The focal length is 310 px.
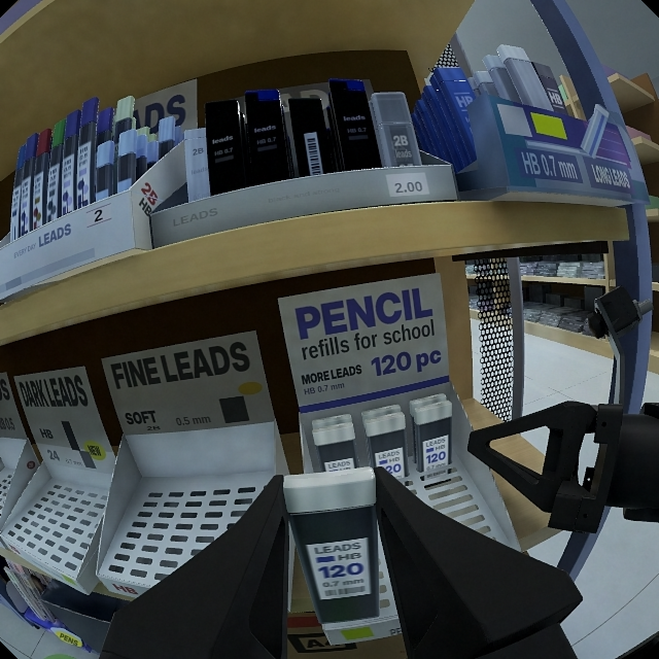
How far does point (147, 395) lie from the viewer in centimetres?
26.7

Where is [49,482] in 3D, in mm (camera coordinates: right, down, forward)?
(-388, 212, 272)

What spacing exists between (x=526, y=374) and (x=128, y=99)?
5.125 ft

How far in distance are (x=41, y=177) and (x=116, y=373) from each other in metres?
0.20

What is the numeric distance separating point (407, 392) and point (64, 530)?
0.39 meters

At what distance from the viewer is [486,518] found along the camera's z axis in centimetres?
18.3

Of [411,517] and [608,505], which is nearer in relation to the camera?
[411,517]

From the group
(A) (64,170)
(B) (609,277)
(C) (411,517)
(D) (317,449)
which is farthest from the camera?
(B) (609,277)

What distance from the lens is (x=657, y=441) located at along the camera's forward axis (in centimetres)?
8.9

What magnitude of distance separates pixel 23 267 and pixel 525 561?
0.811 feet

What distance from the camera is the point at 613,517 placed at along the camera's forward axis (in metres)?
0.39

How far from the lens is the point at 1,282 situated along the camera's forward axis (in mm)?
120

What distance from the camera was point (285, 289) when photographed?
0.43m

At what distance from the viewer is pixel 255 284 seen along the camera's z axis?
0.43m

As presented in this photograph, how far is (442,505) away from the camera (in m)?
0.23

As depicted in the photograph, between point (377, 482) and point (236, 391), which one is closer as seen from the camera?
point (377, 482)

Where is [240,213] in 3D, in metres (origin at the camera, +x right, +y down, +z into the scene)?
(-0.044, -0.057, 0.143)
